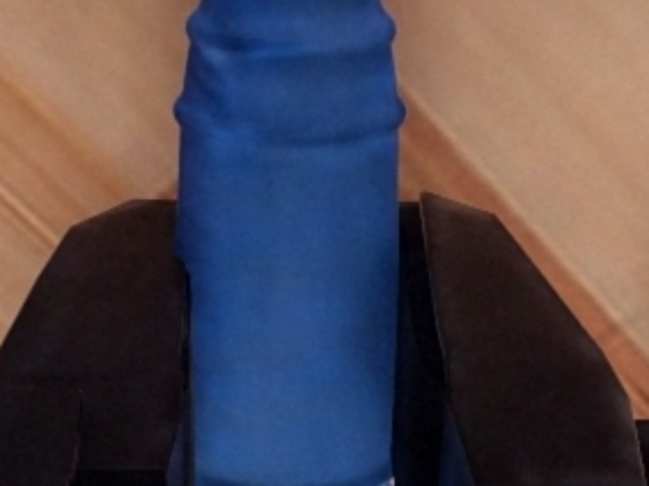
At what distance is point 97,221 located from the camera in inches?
6.34

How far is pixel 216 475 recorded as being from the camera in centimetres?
16.4

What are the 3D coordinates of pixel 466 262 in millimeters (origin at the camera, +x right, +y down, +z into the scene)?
(13, 2, 150)

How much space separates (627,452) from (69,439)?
0.136 feet

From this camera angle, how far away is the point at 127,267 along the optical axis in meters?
0.15

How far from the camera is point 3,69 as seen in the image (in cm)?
18.9

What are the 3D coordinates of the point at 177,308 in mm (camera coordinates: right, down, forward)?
(-13, 6, 147)

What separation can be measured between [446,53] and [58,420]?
0.08m

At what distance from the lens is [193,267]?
154 mm

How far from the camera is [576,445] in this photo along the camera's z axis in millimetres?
124

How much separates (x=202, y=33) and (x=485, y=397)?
0.04 metres

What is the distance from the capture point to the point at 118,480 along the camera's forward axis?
0.413 ft

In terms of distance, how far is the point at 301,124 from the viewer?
147 millimetres

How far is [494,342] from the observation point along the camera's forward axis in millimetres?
137

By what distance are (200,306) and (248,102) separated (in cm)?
2.1

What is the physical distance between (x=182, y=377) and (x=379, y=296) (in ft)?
0.08

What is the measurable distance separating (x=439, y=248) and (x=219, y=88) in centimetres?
2.5

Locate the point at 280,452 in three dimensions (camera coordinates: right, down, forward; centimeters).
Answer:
(-0.4, 2.0, 16.1)
